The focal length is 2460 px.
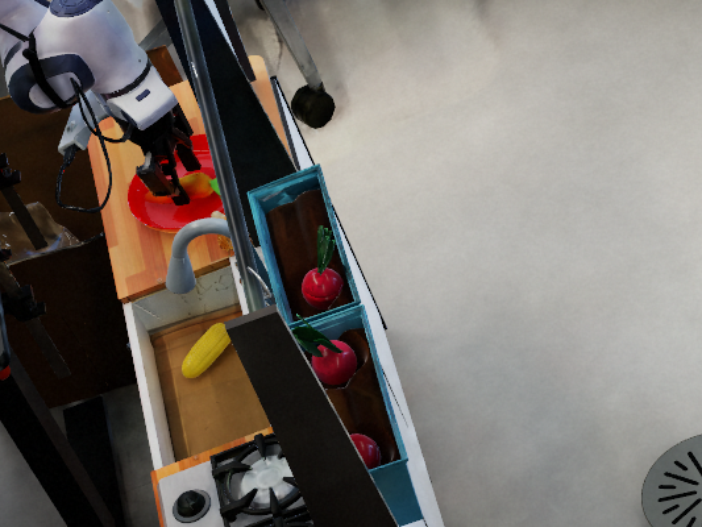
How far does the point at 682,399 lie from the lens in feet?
12.005

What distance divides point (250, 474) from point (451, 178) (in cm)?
125.3

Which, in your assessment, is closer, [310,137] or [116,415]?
[116,415]

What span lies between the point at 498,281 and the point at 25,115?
0.831 m

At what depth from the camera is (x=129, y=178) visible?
3488 millimetres

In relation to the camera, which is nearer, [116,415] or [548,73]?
[116,415]

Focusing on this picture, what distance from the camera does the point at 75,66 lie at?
10.417ft

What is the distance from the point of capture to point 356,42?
4481mm

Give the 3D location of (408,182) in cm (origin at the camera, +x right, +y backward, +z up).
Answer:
(9.8, -417.5, 13.7)

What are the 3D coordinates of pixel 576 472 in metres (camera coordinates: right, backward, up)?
(0.331, -3.624, -0.307)

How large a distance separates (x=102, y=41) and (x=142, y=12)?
1586 millimetres

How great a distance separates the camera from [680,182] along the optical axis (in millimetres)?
3979

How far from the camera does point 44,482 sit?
11.745ft

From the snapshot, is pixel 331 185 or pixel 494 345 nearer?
pixel 494 345

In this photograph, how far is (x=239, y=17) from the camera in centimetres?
464.0

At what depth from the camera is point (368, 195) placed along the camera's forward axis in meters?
4.183

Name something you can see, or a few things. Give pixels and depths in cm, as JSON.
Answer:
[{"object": "yellow corn", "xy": [198, 357], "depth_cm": 329.9}, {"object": "red radish", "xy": [340, 361], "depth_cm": 289.4}, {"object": "faucet", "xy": [178, 283], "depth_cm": 309.7}, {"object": "stove", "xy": [279, 517], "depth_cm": 292.4}]

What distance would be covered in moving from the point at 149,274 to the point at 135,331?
92 millimetres
